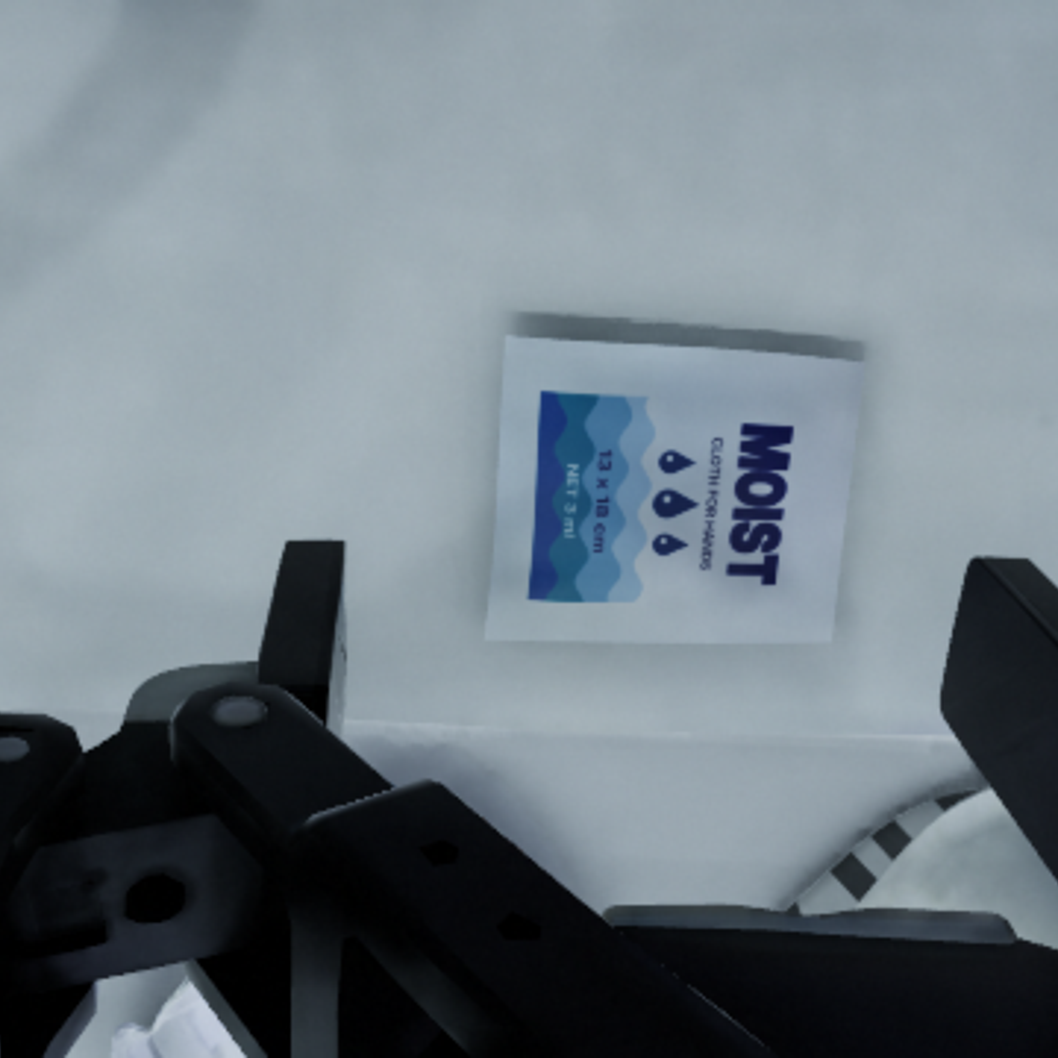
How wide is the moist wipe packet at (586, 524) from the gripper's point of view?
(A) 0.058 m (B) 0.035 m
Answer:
A
